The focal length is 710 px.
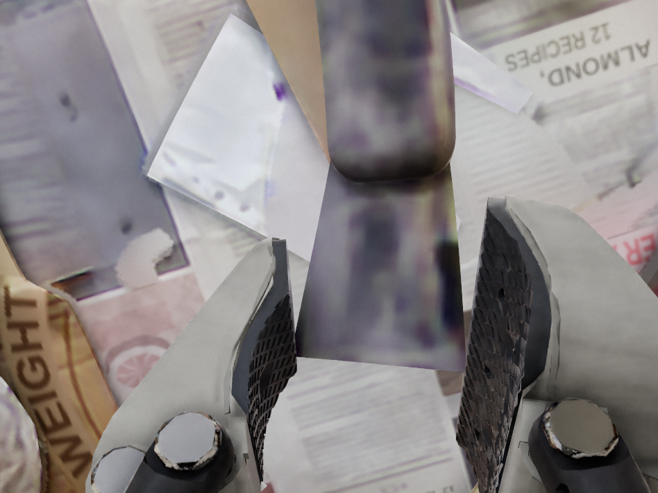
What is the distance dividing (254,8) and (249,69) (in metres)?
0.03

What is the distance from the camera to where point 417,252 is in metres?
0.13

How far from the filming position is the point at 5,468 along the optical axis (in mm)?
336

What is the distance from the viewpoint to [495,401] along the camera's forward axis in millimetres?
111

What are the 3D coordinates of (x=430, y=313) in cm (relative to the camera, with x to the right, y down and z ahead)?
(1.8, 1.2, 12.7)

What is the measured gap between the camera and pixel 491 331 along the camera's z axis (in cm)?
10.8

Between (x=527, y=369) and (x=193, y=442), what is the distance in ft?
0.13

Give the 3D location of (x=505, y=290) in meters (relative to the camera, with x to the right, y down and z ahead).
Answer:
(0.024, 0.006, 0.099)

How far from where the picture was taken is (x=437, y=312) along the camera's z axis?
0.417 feet

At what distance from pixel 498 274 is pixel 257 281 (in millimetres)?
38

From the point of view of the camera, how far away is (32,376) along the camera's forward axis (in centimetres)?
34.3

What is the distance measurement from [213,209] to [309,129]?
0.183 ft

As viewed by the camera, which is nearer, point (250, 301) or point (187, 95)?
point (250, 301)

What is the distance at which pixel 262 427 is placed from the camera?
114 millimetres

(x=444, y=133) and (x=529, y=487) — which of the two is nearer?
(x=529, y=487)

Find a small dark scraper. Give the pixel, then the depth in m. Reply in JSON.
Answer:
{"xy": [401, 115], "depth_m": 0.130}

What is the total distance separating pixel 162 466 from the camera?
0.08m

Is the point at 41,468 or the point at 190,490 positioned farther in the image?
the point at 41,468
